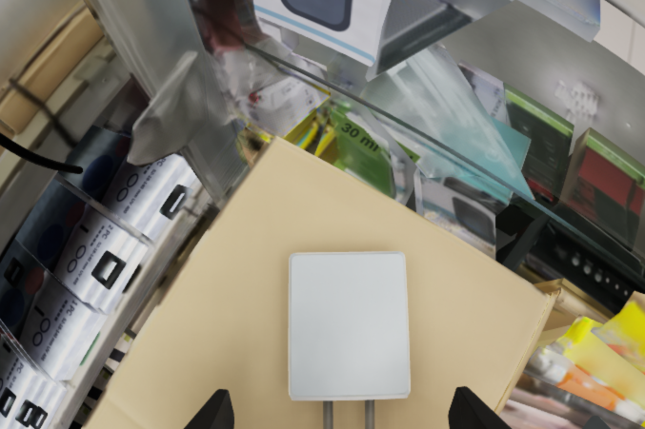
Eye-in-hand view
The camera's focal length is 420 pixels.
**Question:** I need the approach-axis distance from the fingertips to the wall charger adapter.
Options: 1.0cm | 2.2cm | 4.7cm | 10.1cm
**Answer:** 4.7cm

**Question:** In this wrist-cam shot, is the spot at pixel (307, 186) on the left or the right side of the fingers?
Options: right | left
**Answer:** left

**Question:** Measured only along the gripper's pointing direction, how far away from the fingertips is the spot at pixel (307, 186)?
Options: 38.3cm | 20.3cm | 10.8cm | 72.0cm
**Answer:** 10.8cm

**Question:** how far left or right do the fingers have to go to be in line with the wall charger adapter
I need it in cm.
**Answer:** Right by 1.0cm.

